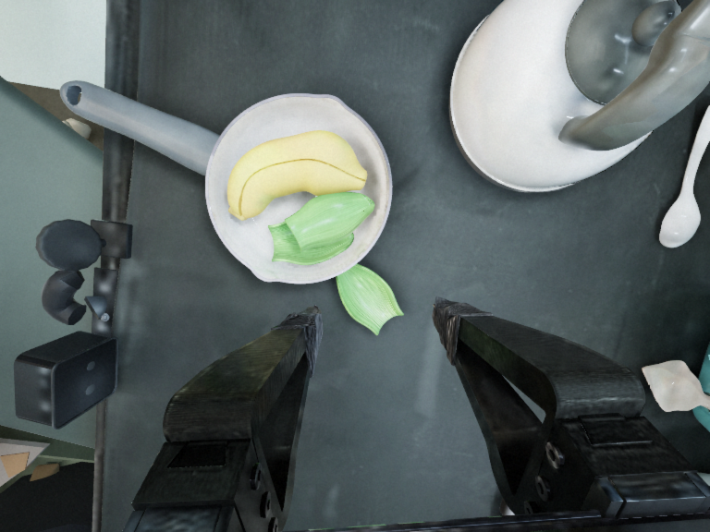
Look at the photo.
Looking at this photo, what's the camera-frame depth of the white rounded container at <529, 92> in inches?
6.4
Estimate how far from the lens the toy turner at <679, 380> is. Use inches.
9.8
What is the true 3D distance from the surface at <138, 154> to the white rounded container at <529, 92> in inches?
9.6
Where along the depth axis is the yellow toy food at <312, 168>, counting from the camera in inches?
7.2
